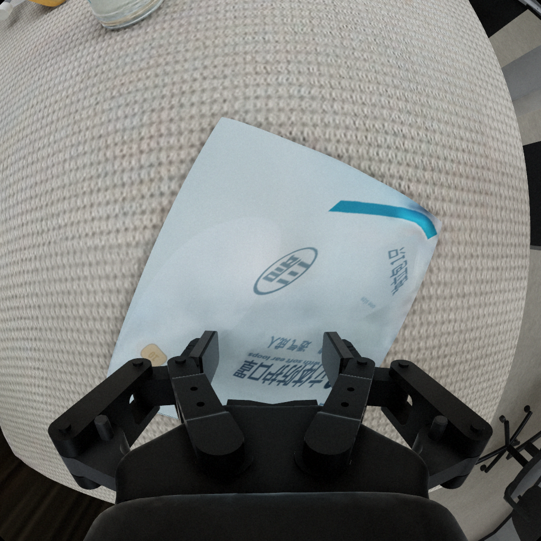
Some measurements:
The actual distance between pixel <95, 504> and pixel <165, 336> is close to 64.9 cm.
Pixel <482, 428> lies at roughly 4.9 cm from the camera.
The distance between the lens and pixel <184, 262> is 16.1 cm.
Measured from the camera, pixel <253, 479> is 4.8 cm away.
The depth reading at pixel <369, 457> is 5.3 cm.
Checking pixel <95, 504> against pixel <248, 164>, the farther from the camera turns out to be pixel <95, 504>.
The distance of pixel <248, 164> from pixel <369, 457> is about 16.1 cm.
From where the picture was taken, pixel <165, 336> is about 16.4 cm away.
